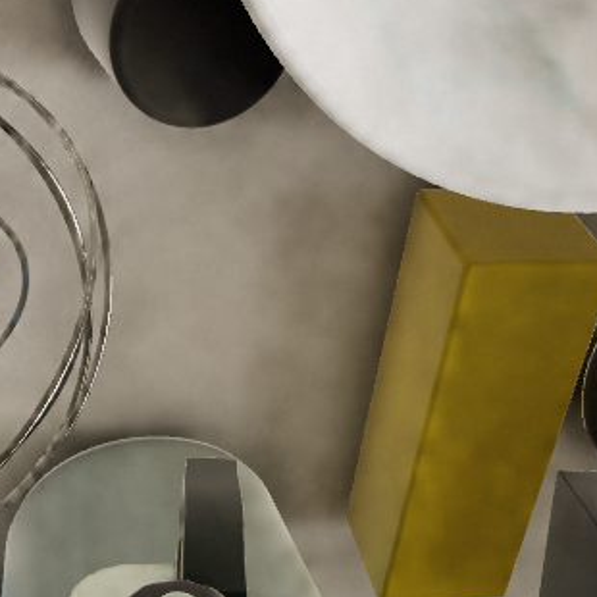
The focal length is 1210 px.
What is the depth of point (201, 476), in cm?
15.7
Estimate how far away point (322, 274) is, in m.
0.229
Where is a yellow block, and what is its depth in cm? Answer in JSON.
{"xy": [459, 453], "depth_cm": 22.5}
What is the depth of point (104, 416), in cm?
24.0
